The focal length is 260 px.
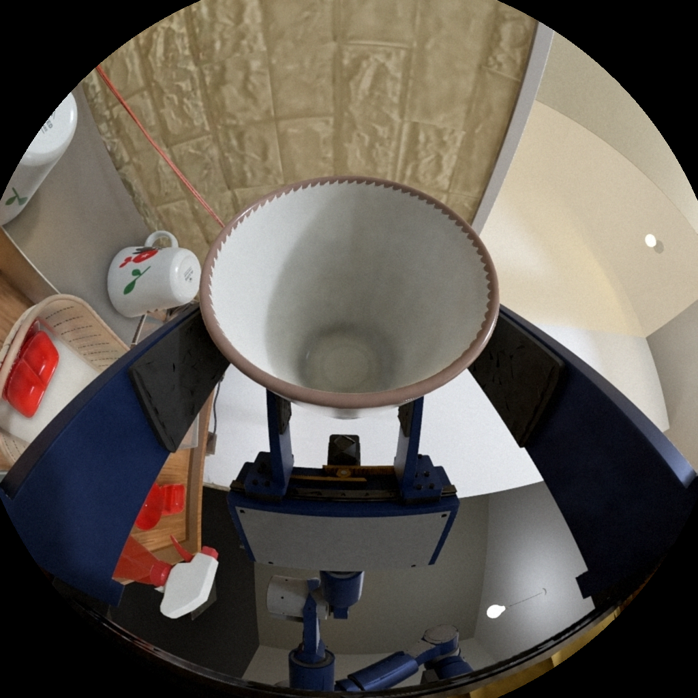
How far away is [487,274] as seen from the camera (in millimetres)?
65

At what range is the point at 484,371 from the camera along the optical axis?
73mm

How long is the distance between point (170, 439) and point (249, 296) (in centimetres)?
5.5

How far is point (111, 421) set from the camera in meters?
0.034

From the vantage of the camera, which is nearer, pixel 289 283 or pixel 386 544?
pixel 289 283

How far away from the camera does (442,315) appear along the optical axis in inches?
3.61

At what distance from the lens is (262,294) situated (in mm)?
96

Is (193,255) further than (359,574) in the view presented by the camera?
Yes

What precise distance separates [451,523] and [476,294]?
15.9 centimetres

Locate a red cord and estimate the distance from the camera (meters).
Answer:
(191,189), 0.178 meters

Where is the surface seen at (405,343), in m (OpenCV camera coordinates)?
(0.028, -0.003, 0.126)

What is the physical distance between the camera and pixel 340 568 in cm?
15.6

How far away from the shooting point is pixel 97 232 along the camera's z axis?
0.512 feet

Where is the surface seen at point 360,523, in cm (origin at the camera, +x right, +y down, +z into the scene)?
(0.7, 11.2, 14.1)

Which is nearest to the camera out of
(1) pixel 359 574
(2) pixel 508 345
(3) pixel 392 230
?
(2) pixel 508 345

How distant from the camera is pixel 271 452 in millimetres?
137

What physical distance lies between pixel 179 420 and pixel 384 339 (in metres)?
0.111

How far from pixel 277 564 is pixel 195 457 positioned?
17.11 inches

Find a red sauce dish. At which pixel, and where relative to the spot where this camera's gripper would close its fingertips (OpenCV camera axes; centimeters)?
(53,358), offset (-33.0, 1.9, 6.5)
